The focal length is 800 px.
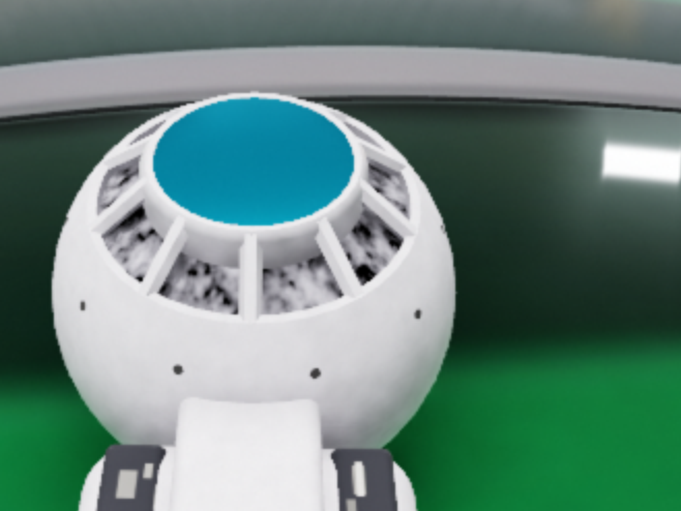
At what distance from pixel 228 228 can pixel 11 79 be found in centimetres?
22.2

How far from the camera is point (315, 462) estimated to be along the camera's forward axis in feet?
0.31

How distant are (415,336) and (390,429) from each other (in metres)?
0.02

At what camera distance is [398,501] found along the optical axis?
0.10 meters

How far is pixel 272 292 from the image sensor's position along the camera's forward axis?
10.3cm

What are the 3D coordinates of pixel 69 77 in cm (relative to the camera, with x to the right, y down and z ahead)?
(-9.9, -6.9, 28.3)

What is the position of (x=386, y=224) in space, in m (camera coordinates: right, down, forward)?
(0.006, -0.004, 0.111)

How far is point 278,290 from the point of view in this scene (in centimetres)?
10.3

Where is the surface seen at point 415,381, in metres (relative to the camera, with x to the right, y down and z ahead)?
(0.011, 0.018, 0.114)

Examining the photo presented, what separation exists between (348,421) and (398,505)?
0.051 ft

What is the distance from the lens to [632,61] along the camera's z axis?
34.5cm

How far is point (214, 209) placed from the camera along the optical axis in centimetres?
10.2

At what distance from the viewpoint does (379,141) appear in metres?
0.12

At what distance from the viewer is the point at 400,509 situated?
3.75 inches

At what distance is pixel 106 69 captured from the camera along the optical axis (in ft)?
0.95

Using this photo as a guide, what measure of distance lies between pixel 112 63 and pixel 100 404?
21.5 cm

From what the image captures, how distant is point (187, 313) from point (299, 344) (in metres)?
0.01

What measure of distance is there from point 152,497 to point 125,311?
0.081 feet
